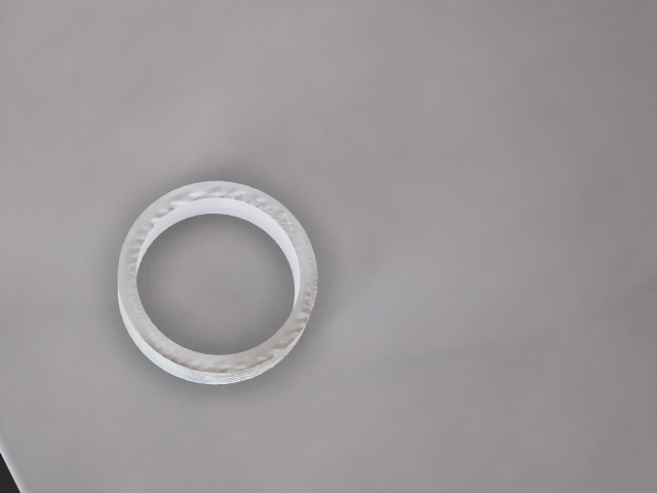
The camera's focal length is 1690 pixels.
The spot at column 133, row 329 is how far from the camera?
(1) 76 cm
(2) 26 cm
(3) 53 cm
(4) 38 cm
(4) 38 cm
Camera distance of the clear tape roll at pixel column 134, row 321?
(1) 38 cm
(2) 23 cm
(1) 38 cm
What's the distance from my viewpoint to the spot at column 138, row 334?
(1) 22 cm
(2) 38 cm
(2) 38 cm
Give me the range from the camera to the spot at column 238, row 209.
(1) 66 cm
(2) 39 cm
(2) 39 cm
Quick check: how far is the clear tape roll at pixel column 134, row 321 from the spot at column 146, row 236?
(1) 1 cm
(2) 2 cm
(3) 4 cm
(2) 2 cm
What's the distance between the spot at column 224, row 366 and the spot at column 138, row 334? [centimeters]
2 cm
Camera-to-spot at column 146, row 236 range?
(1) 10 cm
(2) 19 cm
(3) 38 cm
(3) 38 cm
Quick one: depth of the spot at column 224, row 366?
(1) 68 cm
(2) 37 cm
(2) 37 cm
